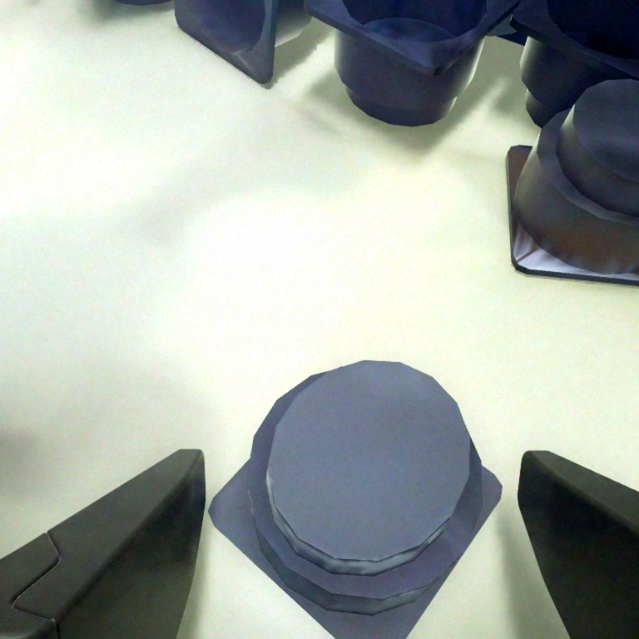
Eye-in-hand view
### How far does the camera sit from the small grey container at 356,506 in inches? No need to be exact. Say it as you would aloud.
four inches

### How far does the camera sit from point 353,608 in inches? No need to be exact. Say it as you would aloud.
four inches

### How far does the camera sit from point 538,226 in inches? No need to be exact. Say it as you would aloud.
six inches

